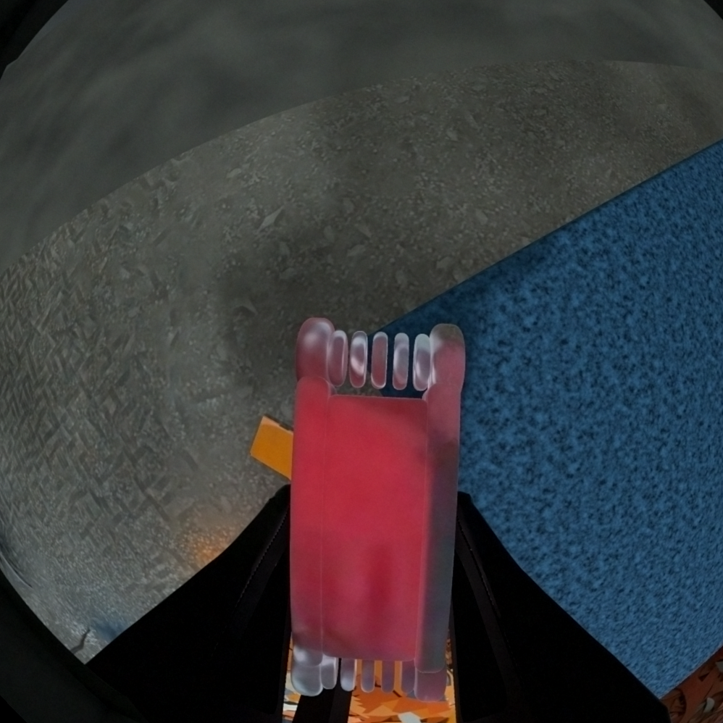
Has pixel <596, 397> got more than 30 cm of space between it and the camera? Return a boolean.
False
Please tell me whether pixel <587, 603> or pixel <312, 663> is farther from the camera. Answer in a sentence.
Pixel <587, 603> is more distant.
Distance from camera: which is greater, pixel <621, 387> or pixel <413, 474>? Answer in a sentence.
My answer is pixel <621, 387>.
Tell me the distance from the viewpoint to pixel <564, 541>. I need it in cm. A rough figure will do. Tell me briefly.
Estimated at 13 cm.
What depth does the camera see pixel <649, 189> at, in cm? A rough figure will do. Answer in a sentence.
It's about 13 cm away.
